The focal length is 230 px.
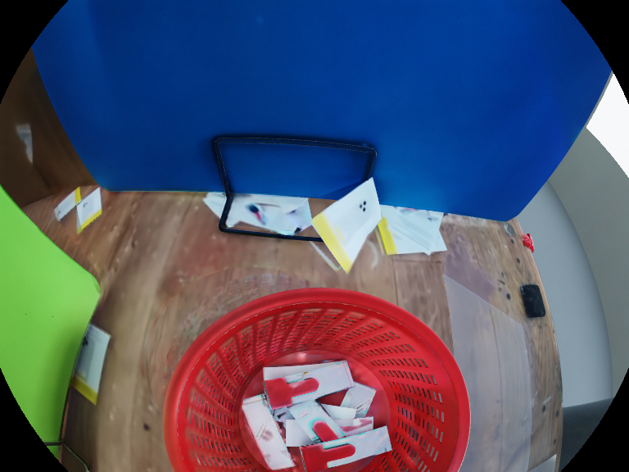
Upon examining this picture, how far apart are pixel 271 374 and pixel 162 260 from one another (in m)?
0.160

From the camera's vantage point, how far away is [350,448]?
4.56 inches

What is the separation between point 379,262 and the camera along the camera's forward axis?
0.741 ft

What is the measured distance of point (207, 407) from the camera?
11.0 centimetres

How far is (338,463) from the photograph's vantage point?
109 mm

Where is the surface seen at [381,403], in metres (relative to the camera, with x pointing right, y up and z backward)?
(0.053, -0.132, -0.148)

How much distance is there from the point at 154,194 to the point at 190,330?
7.70 inches

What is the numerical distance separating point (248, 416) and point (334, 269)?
0.150 m

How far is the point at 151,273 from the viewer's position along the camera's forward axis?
0.201 metres

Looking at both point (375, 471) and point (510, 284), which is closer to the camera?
point (375, 471)

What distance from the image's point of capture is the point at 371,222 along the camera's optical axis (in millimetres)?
232

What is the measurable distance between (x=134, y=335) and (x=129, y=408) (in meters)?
0.073

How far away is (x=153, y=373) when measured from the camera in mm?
147

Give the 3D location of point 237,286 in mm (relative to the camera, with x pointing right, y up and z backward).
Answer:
(-70, -46, -203)

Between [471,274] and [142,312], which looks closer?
[142,312]

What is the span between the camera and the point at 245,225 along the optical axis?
242 mm

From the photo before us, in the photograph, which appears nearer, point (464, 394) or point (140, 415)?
point (464, 394)

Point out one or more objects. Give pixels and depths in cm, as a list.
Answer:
- white paper (344, 237): 20.9 cm
- red plastic basket (443, 367): 10.9 cm
- white tag (320, 426): 12.8 cm
